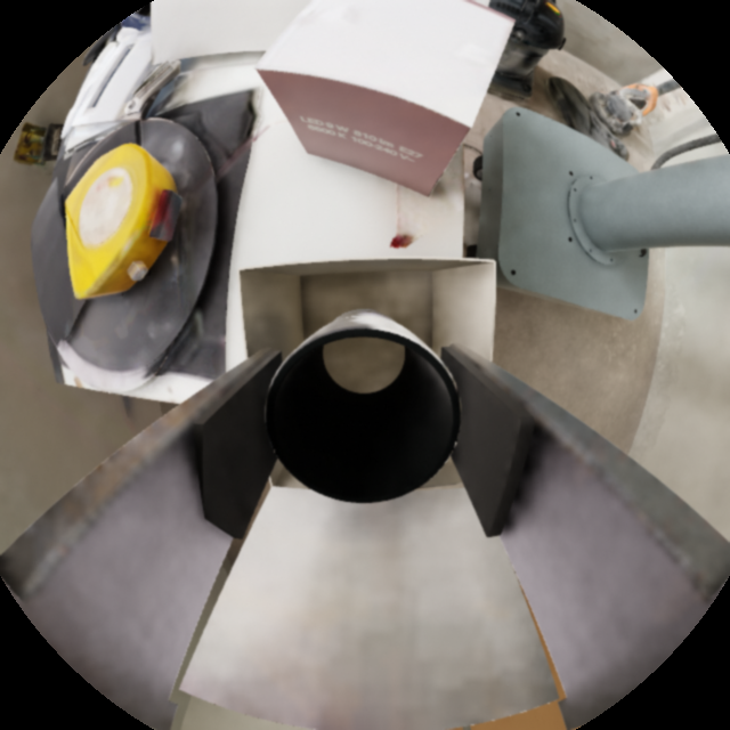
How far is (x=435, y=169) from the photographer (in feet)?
0.381

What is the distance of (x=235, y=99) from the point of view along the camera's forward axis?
0.133 metres

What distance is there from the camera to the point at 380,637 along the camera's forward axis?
4.8 cm

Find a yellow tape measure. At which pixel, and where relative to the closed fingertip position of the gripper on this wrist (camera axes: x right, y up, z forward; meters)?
[104,229], offset (-0.152, 0.087, 0.014)

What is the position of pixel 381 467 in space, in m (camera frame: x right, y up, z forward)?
(0.005, -0.033, 0.091)

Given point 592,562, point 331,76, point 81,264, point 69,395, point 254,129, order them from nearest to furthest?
point 592,562, point 331,76, point 81,264, point 254,129, point 69,395

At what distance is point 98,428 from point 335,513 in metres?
0.927

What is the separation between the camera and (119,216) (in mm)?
108

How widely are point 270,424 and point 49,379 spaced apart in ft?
2.750

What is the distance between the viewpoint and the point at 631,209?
34.9 centimetres

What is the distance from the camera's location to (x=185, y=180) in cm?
14.2

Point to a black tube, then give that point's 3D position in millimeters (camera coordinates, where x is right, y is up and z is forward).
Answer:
(386,447), at (8, -30, 101)

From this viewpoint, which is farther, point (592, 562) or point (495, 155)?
point (495, 155)

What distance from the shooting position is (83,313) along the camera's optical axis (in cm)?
16.3

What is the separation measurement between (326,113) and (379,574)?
0.173 meters

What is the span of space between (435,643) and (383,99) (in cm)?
16.2

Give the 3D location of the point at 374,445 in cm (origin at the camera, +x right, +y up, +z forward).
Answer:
(0.4, -3.0, 10.5)

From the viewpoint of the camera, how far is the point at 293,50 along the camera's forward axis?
6.0 centimetres

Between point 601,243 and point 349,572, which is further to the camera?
point 601,243
